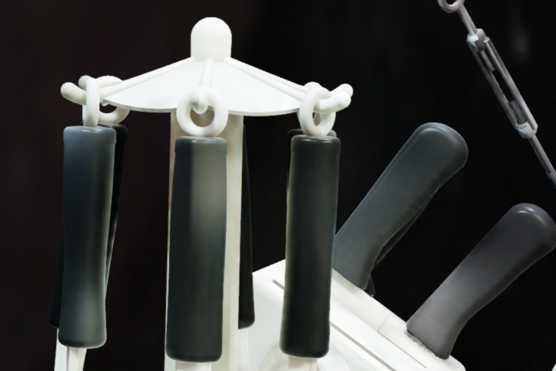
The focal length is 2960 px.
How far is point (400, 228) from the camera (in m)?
0.893
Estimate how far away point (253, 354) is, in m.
0.867
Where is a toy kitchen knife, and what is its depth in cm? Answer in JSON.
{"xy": [363, 235], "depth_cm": 89.1}
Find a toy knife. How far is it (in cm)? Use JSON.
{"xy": [521, 247], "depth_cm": 89.5}
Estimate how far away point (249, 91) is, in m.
0.771
